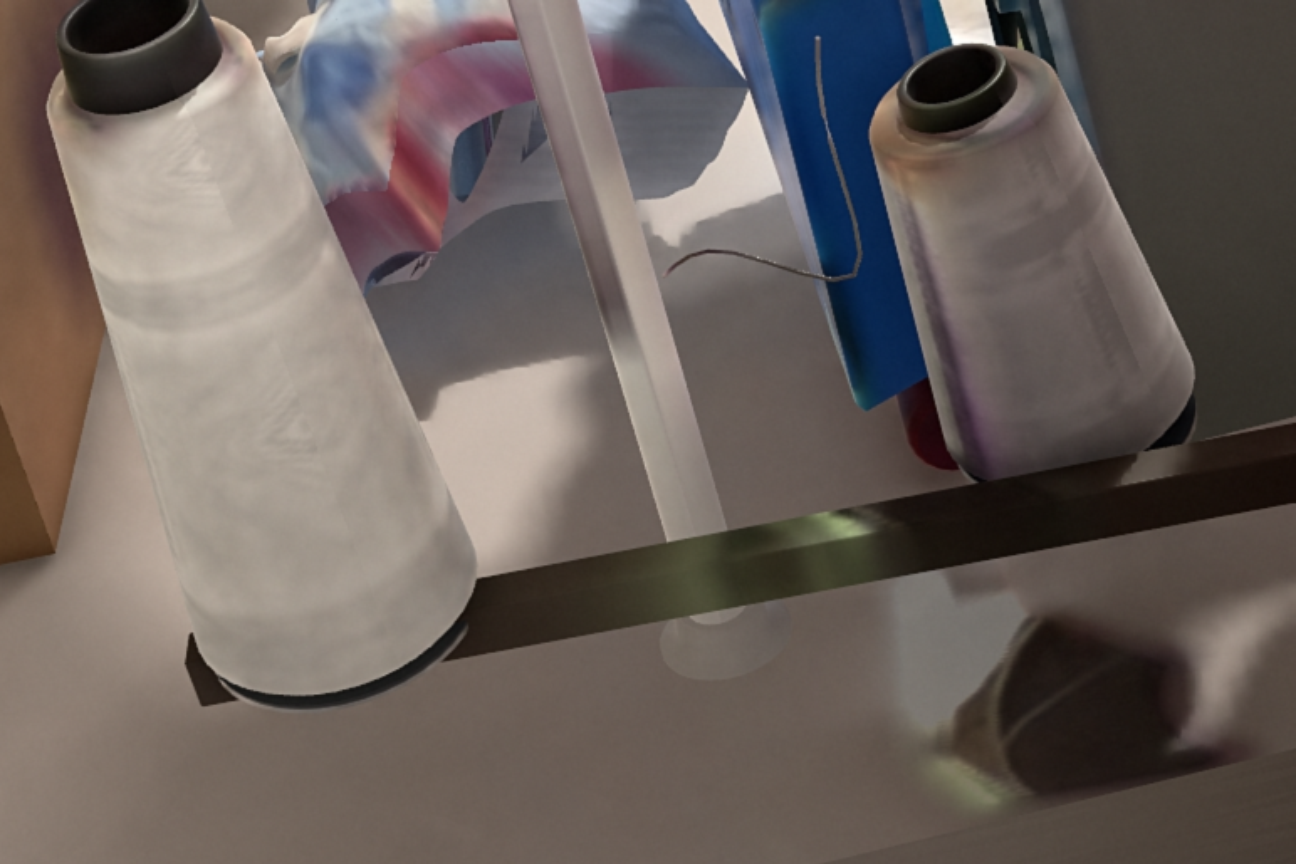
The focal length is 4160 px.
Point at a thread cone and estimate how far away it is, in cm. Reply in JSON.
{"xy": [1009, 349], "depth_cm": 100.2}
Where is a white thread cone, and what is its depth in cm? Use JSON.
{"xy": [284, 480], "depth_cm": 98.5}
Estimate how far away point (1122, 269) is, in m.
1.004
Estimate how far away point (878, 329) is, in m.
1.076
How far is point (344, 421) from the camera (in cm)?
98.5
